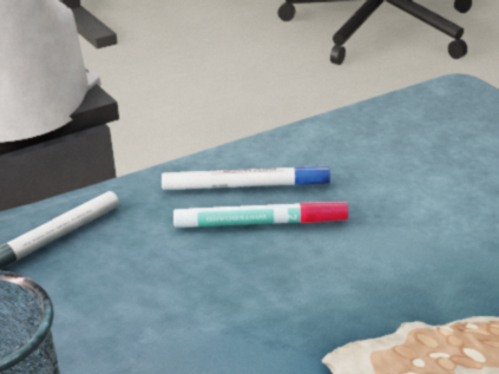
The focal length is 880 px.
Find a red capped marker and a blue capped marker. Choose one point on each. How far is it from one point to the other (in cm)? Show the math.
Red capped marker: at (242, 215), depth ~ 70.1 cm
Blue capped marker: at (242, 175), depth ~ 74.5 cm
Difference across the image ~ 3.7 cm
Depth difference = 74.5 - 70.1 = 4.4 cm
Total distance = sqrt(difference across the image**2 + depth difference**2) = sqrt(3.7**2 + 4.4**2) = 5.7 cm
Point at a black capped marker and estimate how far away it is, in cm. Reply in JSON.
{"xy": [111, 199], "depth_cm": 72.0}
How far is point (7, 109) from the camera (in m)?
0.783
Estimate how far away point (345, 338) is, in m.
0.606
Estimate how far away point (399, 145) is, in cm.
81.0
